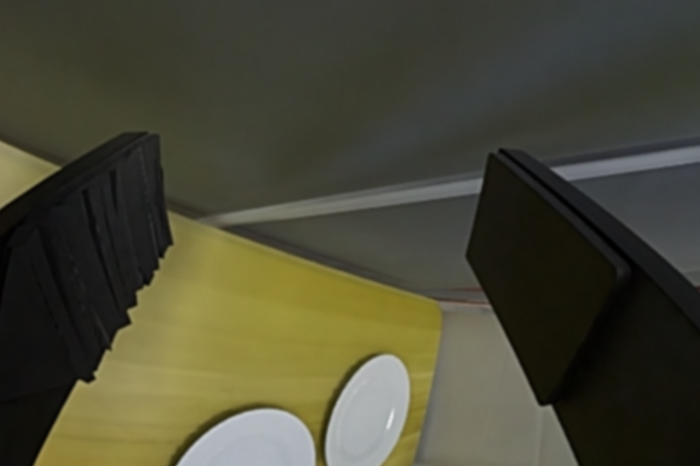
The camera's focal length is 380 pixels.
[request] whats the distance gripper tips -> the point at (303, 458)
[reply] The point at (303, 458) sits 28.6 cm from the gripper's fingertips.
[request] how far ahead of the gripper tips is the point at (372, 390) along its axis
[reply] The axial distance from the jaws to the point at (372, 390) is 16.4 cm.
[request] Report fingertip-to-point at (287, 462) range.
[reply] Right now, the point at (287, 462) is 28.2 cm from the gripper tips.
[request] Check the wrist cam and decide if the hand goes up or down to aim at the point at (372, 390).
[reply] In the camera picture, the vertical way to aim at the point at (372, 390) is down.
[request] Do I correct left or right to get aligned with the point at (372, 390)?
[reply] To center on the point at (372, 390), the arm must translate right.
